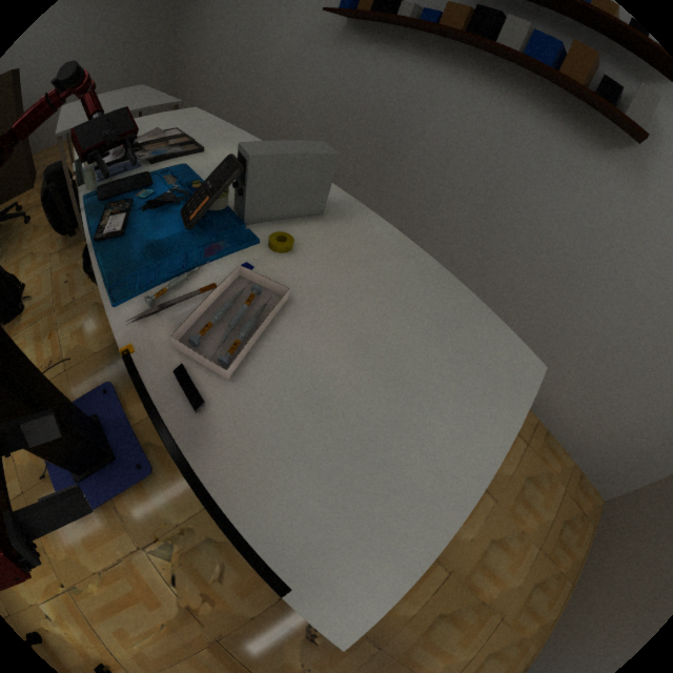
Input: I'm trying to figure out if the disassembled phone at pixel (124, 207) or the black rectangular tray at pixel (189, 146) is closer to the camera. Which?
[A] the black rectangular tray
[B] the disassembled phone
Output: B
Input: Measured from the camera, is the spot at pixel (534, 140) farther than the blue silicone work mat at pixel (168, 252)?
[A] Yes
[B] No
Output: A
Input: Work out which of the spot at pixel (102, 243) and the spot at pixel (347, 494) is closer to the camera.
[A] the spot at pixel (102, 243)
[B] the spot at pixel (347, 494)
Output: B
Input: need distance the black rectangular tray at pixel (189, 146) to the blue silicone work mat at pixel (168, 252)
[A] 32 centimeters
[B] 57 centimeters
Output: B
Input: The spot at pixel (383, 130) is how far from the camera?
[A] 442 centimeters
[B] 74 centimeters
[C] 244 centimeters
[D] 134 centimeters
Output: D
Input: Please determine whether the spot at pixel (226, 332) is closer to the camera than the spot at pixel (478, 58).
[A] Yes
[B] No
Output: A
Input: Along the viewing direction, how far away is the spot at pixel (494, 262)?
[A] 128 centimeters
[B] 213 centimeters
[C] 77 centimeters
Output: A
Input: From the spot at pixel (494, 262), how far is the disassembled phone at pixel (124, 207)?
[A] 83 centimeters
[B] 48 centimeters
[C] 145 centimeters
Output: C
